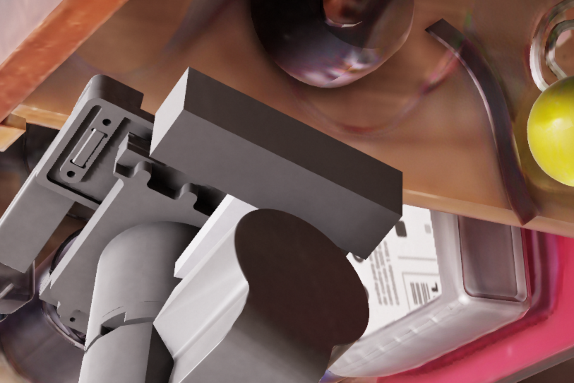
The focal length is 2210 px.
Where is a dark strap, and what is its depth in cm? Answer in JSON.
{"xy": [503, 123], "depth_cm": 121.5}
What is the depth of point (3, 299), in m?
1.341
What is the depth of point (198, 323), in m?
0.743
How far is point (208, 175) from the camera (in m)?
0.787
